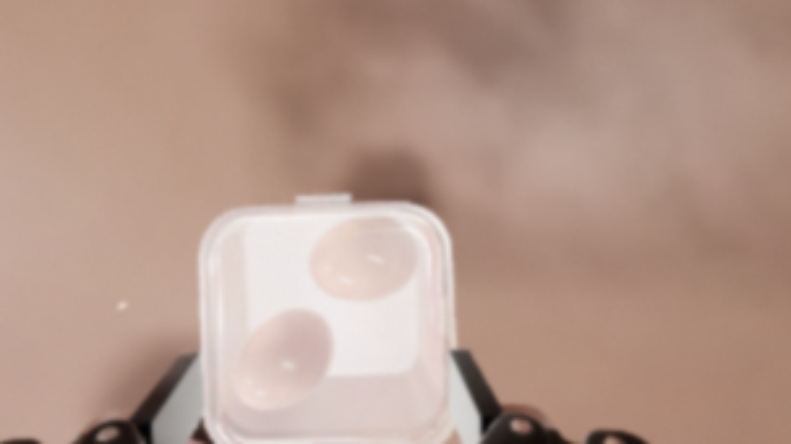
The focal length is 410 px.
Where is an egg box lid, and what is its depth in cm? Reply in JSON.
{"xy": [314, 304], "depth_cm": 15.6}
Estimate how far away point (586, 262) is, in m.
0.221
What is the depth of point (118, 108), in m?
0.217
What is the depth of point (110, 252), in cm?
22.4
